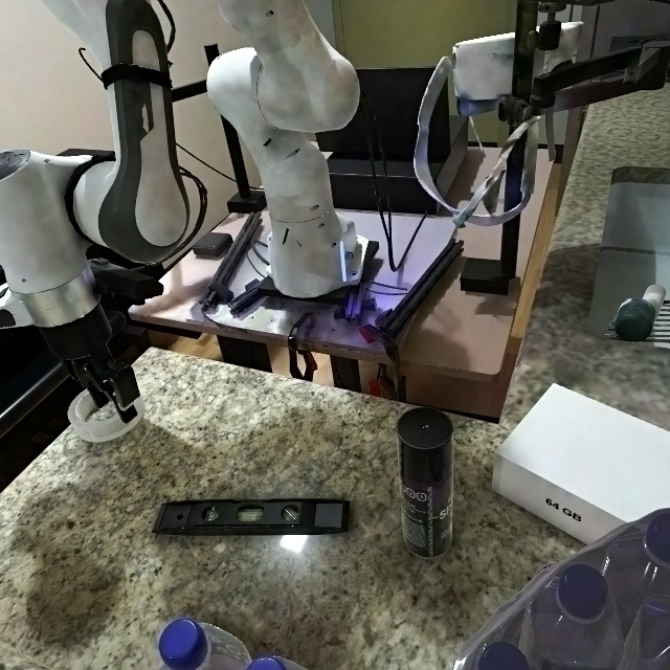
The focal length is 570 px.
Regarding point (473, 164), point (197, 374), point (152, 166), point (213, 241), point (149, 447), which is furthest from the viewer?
point (473, 164)

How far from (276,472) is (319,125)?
1.576 feet

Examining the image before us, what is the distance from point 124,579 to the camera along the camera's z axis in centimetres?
61.9

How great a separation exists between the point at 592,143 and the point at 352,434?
1.083m

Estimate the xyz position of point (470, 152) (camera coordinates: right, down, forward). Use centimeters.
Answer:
(36.8, -49.6, 154.2)

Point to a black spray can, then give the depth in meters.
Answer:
(420,498), 0.536 meters

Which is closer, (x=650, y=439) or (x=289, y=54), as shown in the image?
(x=650, y=439)

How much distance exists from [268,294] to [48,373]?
2.917 feet

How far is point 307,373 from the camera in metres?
1.007

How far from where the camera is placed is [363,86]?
123.8 cm

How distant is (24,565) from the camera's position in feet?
2.121

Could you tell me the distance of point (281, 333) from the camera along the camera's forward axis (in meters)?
0.991

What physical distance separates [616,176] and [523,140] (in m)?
0.563

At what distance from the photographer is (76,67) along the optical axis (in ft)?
6.783

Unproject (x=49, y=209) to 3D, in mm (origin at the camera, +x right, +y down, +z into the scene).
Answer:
(-296, -130, 589)

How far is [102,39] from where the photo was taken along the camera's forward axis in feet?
1.787

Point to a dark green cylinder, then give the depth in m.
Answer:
[643, 314], 0.843 m

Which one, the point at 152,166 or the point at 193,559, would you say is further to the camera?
the point at 193,559

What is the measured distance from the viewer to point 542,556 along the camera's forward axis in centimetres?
58.5
